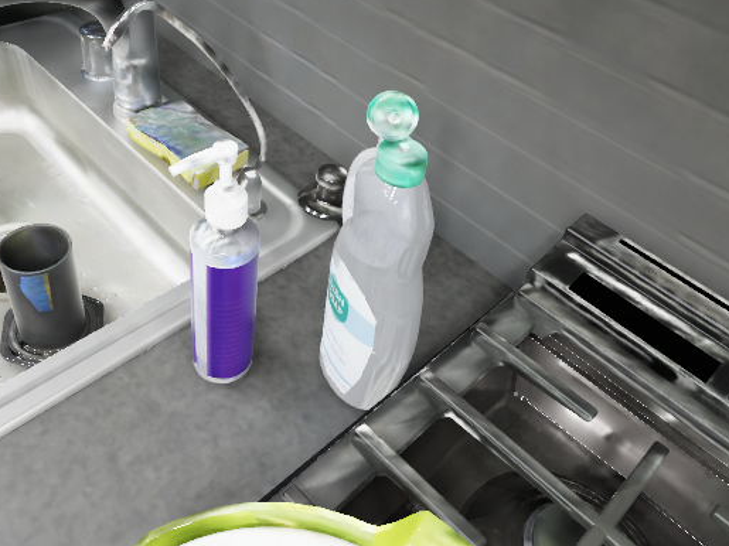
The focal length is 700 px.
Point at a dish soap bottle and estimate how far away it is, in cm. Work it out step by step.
Location: (358, 290)
Edges: (329, 277), (423, 291)
Size in the image = sqrt((423 - 329)^2 + (291 - 277)^2) = 95 px
True size: about 6.8 cm
Distance from the camera = focal length * true size / size in the image = 700 * 6.8 / 95 = 50.1 cm
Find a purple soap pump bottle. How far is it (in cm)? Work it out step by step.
Location: (221, 333)
Edges: (191, 299), (255, 299)
Size in the image = 255 - 191 = 64 px
True size: about 4.5 cm
Distance from the camera = focal length * true size / size in the image = 700 * 4.5 / 64 = 49.2 cm
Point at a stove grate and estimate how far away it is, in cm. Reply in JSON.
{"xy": [515, 321], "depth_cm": 50.2}
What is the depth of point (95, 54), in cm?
81.6
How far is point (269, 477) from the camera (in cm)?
49.4
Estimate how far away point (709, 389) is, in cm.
44.7
